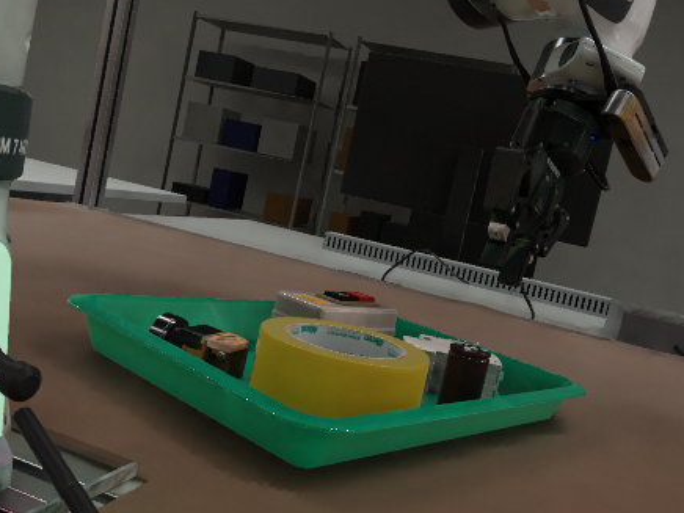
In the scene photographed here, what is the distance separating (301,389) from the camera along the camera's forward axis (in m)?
0.445

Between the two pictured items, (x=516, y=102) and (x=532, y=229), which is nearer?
(x=532, y=229)

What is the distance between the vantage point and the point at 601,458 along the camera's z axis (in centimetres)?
53.2

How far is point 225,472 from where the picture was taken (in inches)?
14.84

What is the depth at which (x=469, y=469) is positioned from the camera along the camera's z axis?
454 mm

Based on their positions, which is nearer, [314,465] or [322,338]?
[314,465]

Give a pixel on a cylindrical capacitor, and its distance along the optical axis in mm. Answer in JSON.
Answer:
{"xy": [457, 383], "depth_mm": 539}

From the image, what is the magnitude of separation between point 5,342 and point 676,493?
0.417 metres

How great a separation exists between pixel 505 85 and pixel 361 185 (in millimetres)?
410

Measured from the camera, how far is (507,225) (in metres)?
0.691

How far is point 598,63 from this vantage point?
668 millimetres

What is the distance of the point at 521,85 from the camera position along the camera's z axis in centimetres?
172.8

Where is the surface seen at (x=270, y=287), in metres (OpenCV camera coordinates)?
(-0.090, 0.040, 0.969)

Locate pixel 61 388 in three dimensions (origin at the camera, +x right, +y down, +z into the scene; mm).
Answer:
(-163, 77, 449)

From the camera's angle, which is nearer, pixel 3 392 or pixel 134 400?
pixel 3 392

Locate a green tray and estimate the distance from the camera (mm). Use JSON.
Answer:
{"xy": [309, 446], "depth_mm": 393}

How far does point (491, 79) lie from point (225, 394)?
1.465 metres

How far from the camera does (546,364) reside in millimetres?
843

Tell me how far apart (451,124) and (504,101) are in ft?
0.432
